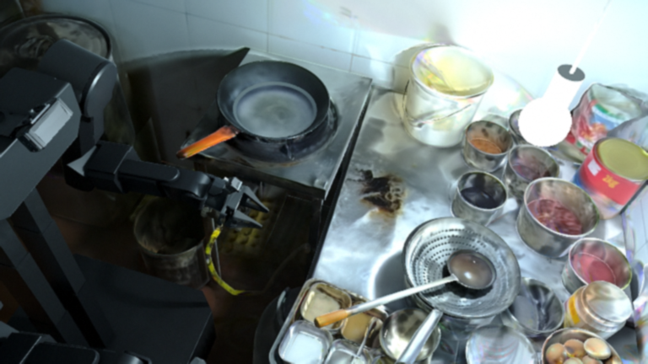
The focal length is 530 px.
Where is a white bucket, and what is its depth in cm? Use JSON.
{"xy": [451, 76], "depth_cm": 172.6}
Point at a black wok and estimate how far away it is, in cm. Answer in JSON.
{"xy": [281, 89], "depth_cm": 164.2}
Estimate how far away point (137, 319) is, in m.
1.763
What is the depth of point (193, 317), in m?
1.785
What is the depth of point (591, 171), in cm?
147.4
